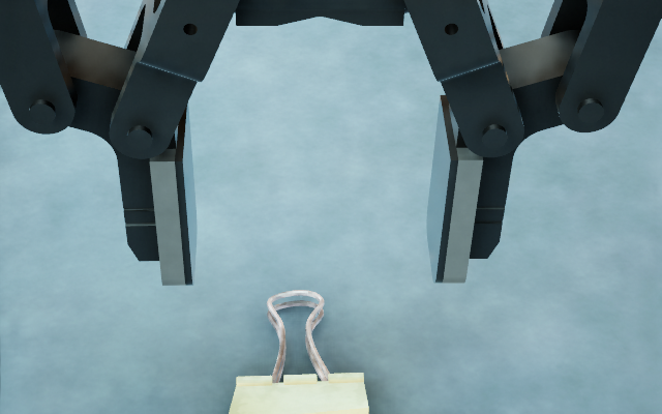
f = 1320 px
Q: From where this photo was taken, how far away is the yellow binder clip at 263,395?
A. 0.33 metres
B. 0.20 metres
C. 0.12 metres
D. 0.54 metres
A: A
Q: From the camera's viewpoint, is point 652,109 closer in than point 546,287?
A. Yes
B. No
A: B
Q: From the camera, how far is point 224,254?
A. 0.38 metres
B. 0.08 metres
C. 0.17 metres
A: A
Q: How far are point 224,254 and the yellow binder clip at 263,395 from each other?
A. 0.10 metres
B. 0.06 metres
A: B
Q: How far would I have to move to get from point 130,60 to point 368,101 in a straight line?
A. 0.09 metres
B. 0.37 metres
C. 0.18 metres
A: C
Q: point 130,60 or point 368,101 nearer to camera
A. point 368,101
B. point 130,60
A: B
